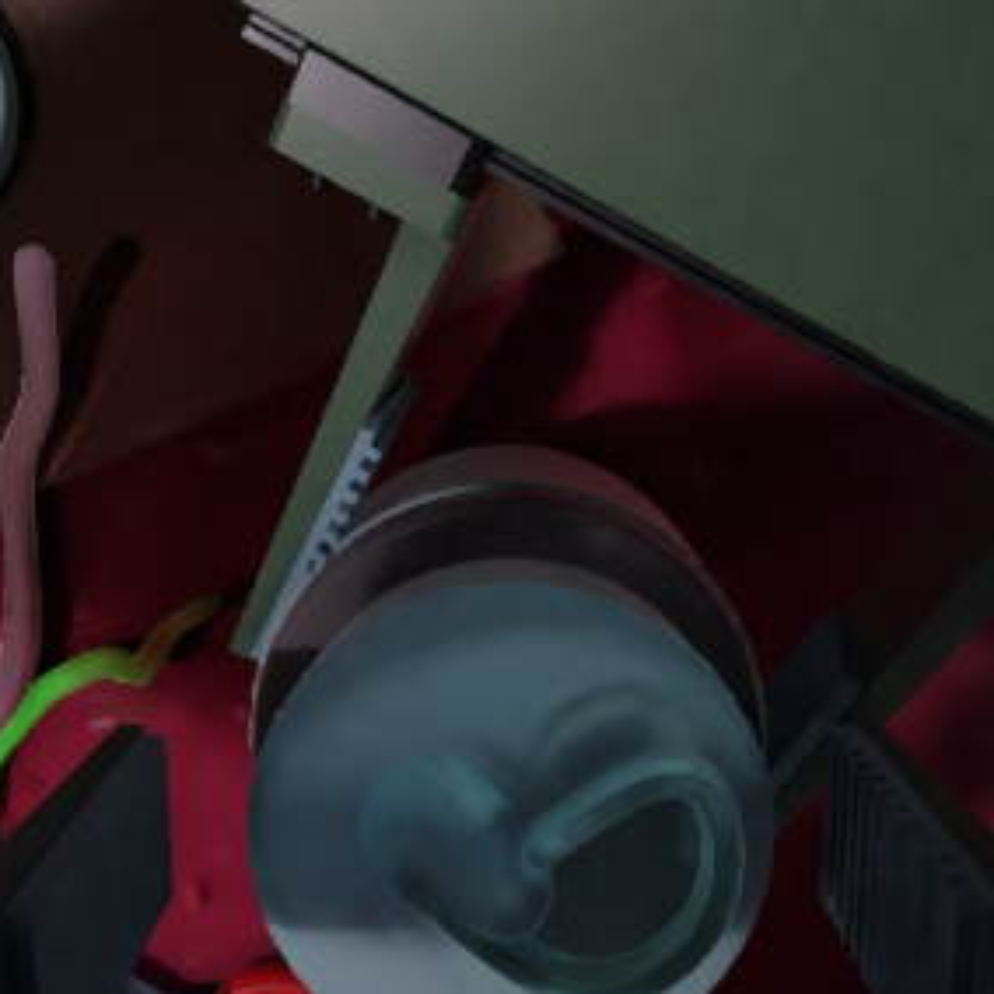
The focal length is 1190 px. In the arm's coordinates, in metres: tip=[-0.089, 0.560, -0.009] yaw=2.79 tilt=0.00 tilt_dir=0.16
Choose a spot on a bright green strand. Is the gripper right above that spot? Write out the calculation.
Bright green strand: at (68, 680)
Spot straight below the gripper: (500, 732)
Error right in the image ~ -0.087 m
Error up in the image ~ -0.010 m (as if seen from straight overhead; perspective puts the point's pixel above the landing spot)
Image right, in the arm's axes = (cos(yaw), sin(yaw)) = (cos(2.79), sin(2.79)) = (-0.939, 0.344)
Image up, in the arm's axes = (-sin(yaw), cos(yaw)) = (-0.344, -0.939)
Move = error right * image right + error up * image up = -0.087 * (-0.939, 0.344) + (-0.010) * (-0.344, -0.939) = (0.085, -0.021) m
New position = tip + move = (-0.089, 0.560) + (0.085, -0.021) = (-0.004, 0.539) m
Distance to move = sqrt(0.085**2 + (-0.021)**2) = 0.088 m
Lined up (within 0.02 m)? 0.088 >= 0.02, so no
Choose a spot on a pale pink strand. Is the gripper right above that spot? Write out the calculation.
Pale pink strand: at (40, 400)
Spot straight below the gripper: (500, 732)
Error right in the image ~ -0.086 m
Error up in the image ~ 0.046 m
Image right, in the arm's axes = (cos(yaw), sin(yaw)) = (cos(2.79), sin(2.79)) = (-0.939, 0.344)
Image up, in the arm's axes = (-sin(yaw), cos(yaw)) = (-0.344, -0.939)
Move = error right * image right + error up * image up = -0.086 * (-0.939, 0.344) + 0.046 * (-0.344, -0.939) = (0.065, -0.073) m
New position = tip + move = (-0.089, 0.560) + (0.065, -0.073) = (-0.024, 0.487) m
Distance to move = sqrt(0.065**2 + (-0.073)**2) = 0.098 m
Lined up (within 0.02 m)? 0.098 >= 0.02, so no
